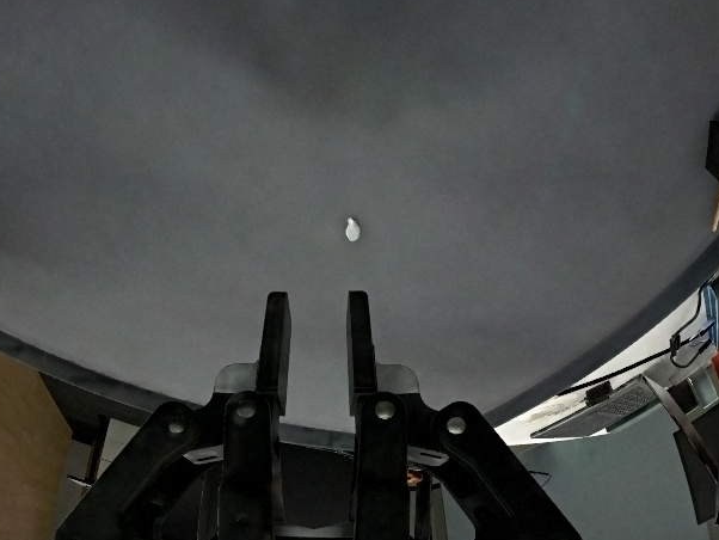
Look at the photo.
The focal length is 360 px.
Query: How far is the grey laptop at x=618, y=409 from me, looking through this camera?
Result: 610 millimetres
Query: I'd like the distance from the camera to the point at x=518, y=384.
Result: 385 millimetres
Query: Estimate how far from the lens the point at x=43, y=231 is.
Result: 167 millimetres
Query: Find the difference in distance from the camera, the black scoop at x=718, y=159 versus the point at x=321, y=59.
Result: 30 millimetres
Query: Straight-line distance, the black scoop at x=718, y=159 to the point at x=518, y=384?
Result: 317 millimetres
